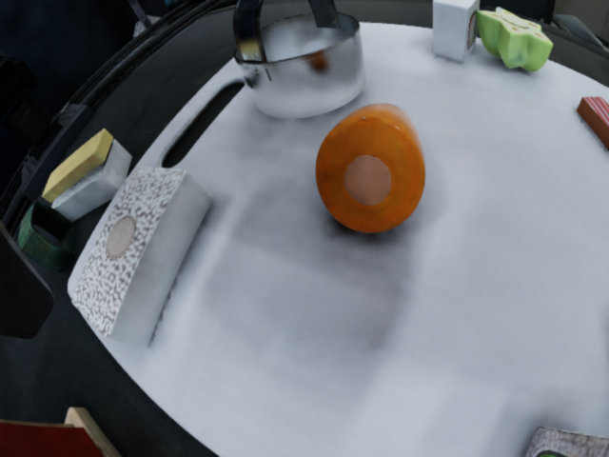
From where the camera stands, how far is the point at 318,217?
0.098m

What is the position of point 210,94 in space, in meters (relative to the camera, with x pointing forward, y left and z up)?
(0.165, 0.065, 0.093)

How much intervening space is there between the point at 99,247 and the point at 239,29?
0.110 m

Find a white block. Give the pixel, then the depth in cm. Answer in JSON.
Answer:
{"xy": [117, 271], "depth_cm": 8.3}

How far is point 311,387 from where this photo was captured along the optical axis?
0.236 feet

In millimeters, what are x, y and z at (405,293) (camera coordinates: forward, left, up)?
(78, -31, -20)

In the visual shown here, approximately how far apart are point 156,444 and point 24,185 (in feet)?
1.192

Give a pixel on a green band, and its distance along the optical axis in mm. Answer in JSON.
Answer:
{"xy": [51, 257], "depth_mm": 121}

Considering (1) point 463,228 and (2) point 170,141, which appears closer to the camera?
(1) point 463,228

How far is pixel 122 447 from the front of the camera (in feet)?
0.247

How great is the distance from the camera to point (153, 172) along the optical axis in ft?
0.338

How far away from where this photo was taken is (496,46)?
10.9cm

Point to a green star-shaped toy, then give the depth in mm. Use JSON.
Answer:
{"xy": [526, 35], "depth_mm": 86}

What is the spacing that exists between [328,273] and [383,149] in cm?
4.3

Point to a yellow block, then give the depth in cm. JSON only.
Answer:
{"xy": [75, 162], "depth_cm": 13.2}

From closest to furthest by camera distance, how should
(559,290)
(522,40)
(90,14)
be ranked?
(559,290), (522,40), (90,14)

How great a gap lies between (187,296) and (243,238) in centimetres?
3.2

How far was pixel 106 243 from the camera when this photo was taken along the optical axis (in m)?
0.092

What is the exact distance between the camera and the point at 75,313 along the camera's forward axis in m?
0.116

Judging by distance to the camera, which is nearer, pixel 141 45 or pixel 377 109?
pixel 377 109

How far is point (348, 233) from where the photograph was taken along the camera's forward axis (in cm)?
9.3
